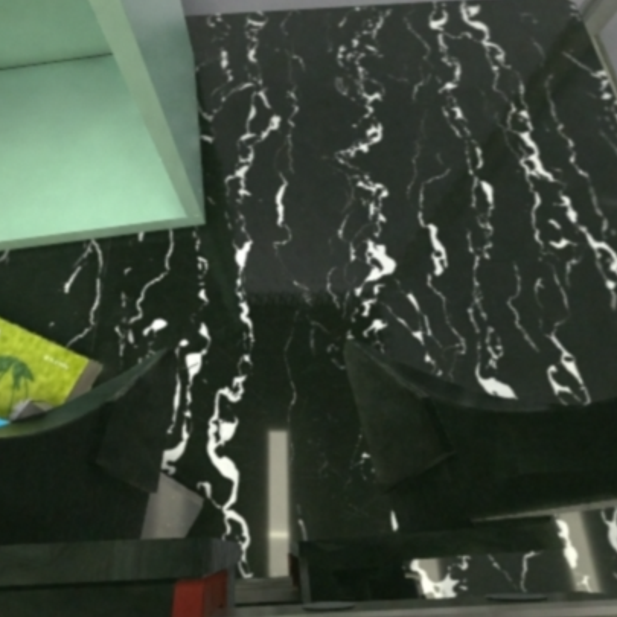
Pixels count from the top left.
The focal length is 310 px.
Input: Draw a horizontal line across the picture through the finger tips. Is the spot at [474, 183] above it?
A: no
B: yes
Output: B
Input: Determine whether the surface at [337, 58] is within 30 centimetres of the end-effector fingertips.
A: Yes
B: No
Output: B
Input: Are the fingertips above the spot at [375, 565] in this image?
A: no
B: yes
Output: B
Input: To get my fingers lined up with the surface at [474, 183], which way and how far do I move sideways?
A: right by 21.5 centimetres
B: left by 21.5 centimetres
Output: A
